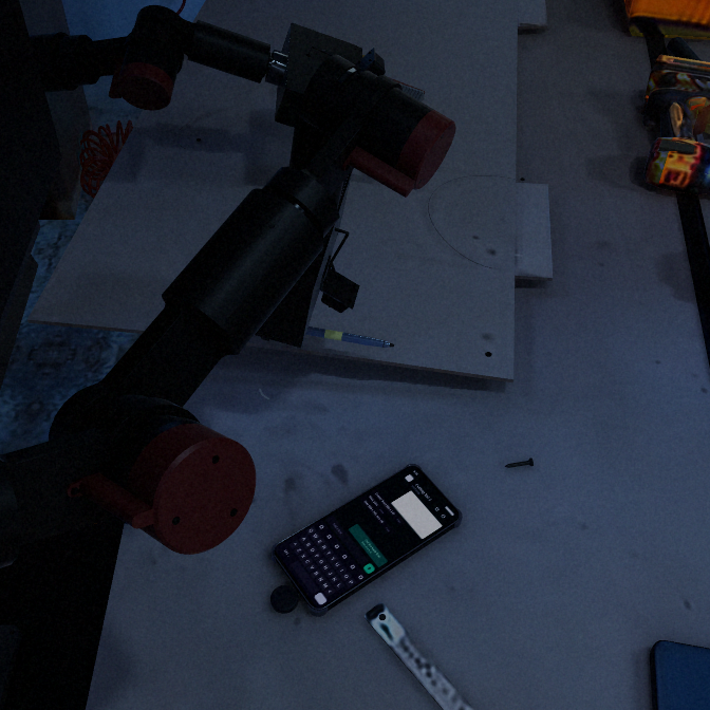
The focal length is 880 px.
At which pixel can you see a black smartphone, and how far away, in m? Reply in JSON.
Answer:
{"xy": [415, 521], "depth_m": 0.791}

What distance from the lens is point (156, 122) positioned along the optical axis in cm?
115.3

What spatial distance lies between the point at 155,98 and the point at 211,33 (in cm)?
9.7

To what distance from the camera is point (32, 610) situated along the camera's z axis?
49.77 inches

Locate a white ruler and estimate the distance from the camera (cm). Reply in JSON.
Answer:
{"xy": [409, 649], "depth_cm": 71.9}

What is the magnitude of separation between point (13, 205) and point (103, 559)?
79.4 cm

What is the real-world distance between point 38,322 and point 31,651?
545 mm

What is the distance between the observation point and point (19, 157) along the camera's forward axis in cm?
65.5

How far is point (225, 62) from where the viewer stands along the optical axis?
94.7cm

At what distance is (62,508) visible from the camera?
0.463 m

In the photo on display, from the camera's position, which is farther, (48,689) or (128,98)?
(48,689)

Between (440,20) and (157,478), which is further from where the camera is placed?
(440,20)

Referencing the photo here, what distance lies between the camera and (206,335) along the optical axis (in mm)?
549

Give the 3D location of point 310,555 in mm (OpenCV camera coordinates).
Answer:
(-38, 172, 769)

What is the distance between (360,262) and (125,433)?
0.545 meters

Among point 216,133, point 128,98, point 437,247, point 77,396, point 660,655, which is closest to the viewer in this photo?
point 77,396

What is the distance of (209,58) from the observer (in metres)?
0.943

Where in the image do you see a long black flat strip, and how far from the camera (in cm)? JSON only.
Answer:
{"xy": [702, 282], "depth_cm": 101.9}

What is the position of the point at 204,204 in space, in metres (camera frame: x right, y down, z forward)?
(-0.175, -0.176, 1.039)

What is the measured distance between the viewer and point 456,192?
1089mm
